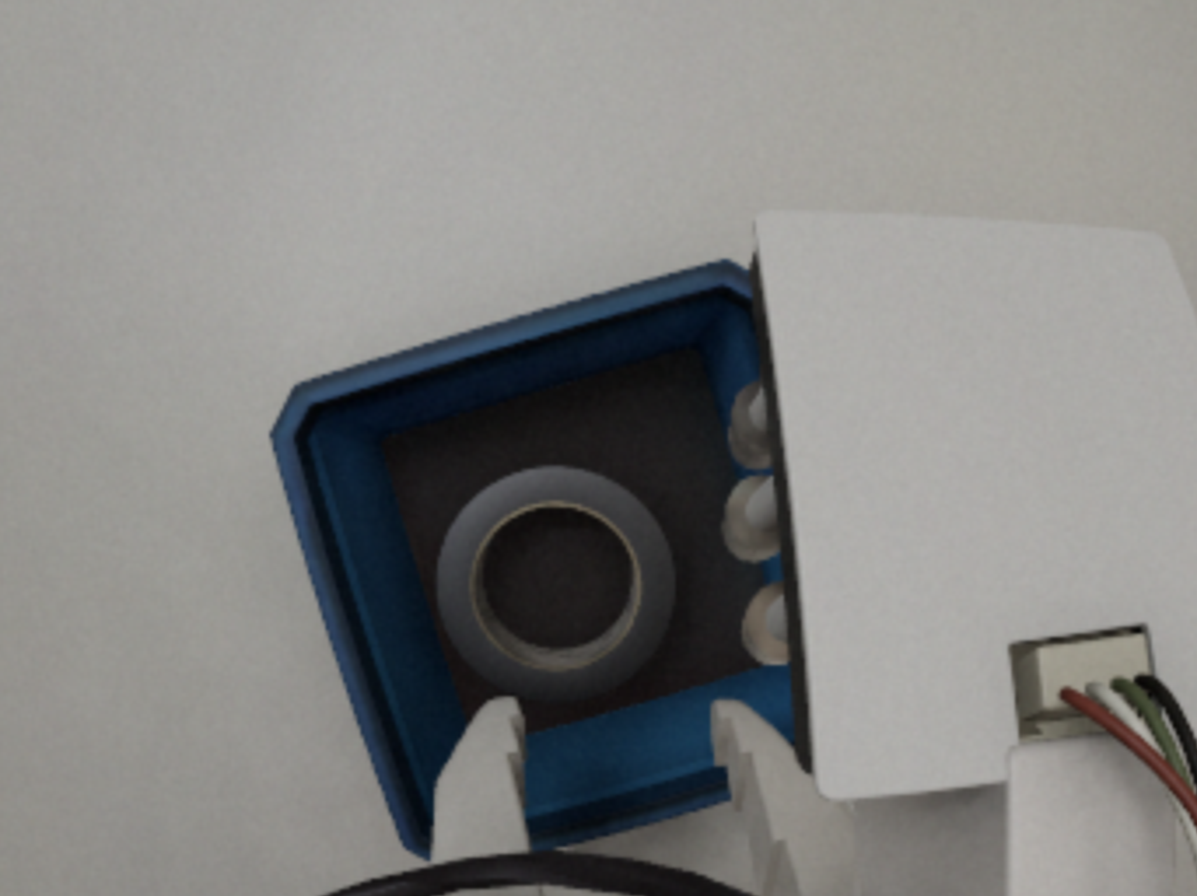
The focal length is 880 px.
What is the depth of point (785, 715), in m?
0.197
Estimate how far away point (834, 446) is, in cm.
4.6
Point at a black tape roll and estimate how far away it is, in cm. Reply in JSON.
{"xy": [596, 498], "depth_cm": 21.1}
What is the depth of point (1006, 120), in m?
0.236
